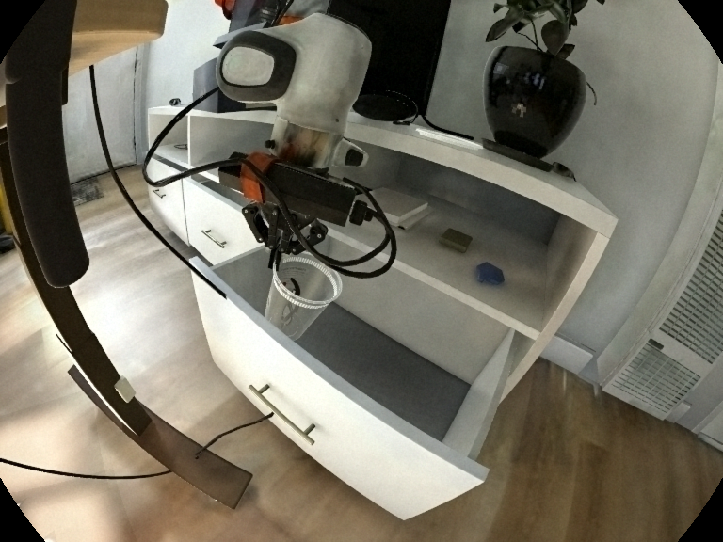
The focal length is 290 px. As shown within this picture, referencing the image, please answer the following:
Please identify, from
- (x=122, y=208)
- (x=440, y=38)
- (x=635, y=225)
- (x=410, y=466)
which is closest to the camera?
(x=410, y=466)

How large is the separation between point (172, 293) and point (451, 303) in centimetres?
91.1

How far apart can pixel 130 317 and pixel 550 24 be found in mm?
1315

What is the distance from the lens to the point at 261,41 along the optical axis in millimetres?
220

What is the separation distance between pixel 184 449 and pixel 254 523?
0.658 feet

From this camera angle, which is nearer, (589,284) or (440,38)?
(440,38)

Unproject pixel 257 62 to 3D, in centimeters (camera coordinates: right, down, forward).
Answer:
(-10.8, -21.7, 22.9)

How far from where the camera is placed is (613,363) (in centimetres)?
64.3

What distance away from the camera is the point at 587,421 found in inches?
25.54

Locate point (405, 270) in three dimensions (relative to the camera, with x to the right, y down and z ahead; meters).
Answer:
(0.073, -0.001, 0.475)

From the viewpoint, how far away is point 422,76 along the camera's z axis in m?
0.554

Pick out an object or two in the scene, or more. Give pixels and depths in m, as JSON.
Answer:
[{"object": "potted plant", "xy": [550, 95], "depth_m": 0.365}]

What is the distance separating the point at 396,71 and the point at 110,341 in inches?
43.89

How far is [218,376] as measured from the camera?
2.148 ft

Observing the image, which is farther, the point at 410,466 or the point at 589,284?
the point at 589,284

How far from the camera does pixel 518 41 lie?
558 millimetres

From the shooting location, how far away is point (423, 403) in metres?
0.565

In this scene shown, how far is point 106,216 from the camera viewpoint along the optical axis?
123.8cm
